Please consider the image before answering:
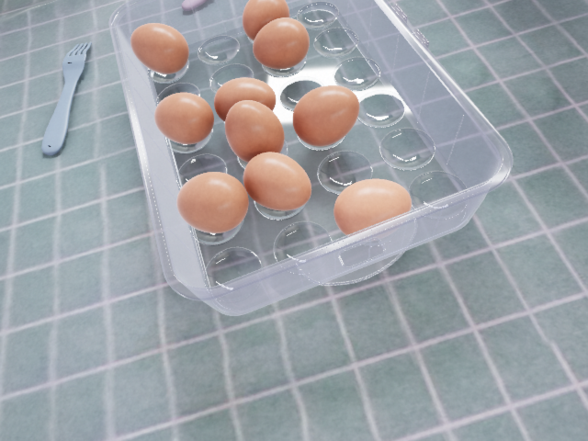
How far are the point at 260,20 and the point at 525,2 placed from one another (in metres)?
0.254

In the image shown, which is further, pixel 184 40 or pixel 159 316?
pixel 184 40

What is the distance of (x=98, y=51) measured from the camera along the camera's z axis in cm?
49.5

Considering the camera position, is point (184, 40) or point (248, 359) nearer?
point (248, 359)

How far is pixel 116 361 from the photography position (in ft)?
1.022

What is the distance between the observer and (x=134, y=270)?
13.65 inches

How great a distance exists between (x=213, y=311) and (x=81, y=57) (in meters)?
0.326

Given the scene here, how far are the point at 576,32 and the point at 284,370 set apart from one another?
386mm

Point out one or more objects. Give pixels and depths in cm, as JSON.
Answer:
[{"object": "blue fork", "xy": [51, 136], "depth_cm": 42.7}, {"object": "brown egg", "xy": [218, 207], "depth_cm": 30.8}]

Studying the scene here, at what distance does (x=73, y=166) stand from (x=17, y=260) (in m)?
0.095

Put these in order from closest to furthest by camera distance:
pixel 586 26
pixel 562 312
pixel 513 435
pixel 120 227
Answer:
pixel 513 435, pixel 562 312, pixel 120 227, pixel 586 26

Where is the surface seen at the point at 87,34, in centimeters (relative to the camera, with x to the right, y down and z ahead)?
(-23.1, -20.8, 51.5)

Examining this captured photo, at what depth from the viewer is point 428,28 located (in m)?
0.440

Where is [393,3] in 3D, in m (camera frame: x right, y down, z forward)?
(0.101, -0.221, 0.468)

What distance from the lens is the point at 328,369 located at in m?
0.289

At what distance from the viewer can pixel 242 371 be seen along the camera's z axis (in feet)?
0.971

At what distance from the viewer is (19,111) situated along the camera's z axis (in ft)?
1.516

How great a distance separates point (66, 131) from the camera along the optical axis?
1.415ft
